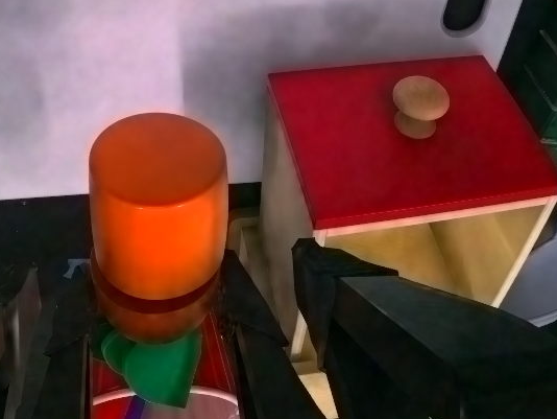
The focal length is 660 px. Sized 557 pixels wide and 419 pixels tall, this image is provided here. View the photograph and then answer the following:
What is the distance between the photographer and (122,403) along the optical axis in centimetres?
35.3

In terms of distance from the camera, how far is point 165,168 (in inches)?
6.34

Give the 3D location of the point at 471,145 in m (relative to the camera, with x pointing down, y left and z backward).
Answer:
(-0.026, -0.085, -0.279)

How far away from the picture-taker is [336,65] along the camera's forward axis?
312mm

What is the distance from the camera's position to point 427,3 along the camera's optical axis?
294 millimetres

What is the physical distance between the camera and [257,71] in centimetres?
30.4

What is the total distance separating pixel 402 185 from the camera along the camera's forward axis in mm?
262

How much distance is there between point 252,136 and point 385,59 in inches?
3.07

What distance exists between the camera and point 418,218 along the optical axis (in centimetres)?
26.2

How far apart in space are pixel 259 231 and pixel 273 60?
0.12 m

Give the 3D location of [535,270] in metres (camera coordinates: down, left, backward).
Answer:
(0.048, -0.205, -0.498)

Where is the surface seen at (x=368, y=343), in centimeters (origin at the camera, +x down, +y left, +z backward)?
(2.3, -1.6, -11.3)

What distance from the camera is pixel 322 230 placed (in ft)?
0.83

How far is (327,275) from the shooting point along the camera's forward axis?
0.13 metres
